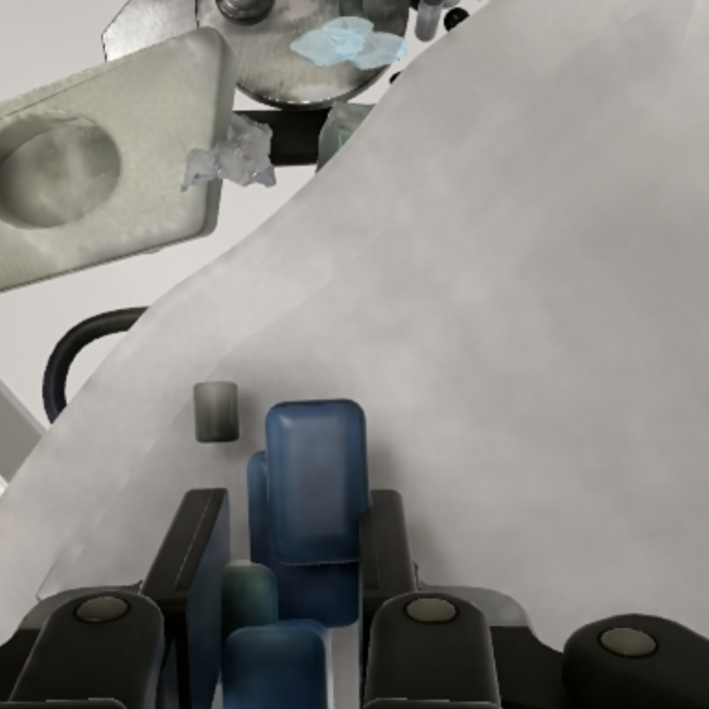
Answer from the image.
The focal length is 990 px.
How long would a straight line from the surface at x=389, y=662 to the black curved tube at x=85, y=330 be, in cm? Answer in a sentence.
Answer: Going straight from the surface at x=389, y=662 to the black curved tube at x=85, y=330 covers 14.0 centimeters.
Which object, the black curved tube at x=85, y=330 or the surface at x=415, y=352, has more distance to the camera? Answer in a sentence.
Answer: Of the black curved tube at x=85, y=330 and the surface at x=415, y=352, the one farther from the camera is the black curved tube at x=85, y=330.
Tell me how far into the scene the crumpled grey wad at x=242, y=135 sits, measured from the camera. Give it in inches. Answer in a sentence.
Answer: Relative to the camera, the crumpled grey wad at x=242, y=135 sits at a depth of 7.7 inches.
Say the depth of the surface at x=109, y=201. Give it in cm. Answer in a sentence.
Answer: The surface at x=109, y=201 is at a depth of 19.7 centimeters.
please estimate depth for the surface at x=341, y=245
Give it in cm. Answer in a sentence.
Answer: The surface at x=341, y=245 is at a depth of 16.2 centimeters.
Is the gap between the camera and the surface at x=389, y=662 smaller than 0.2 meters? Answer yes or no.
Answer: yes
